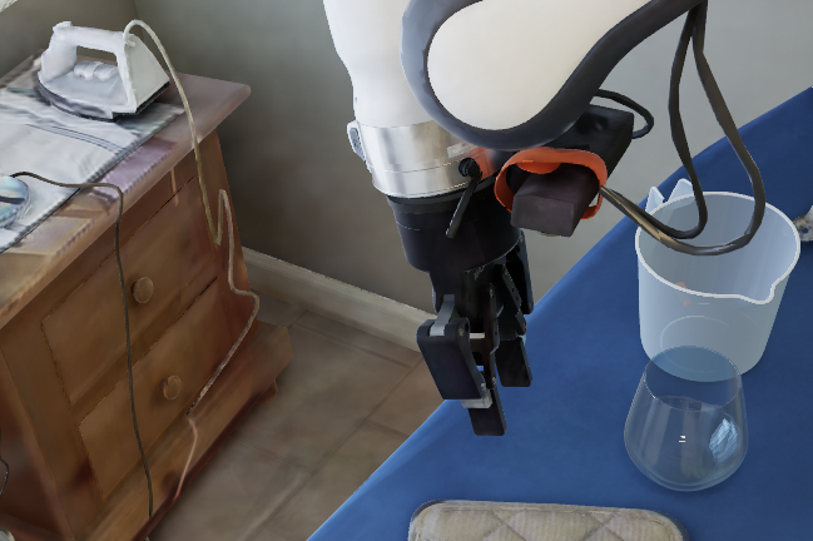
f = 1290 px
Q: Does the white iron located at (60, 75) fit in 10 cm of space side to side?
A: Nope
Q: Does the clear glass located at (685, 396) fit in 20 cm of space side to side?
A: Yep
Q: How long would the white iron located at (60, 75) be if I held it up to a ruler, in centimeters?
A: Approx. 22 cm
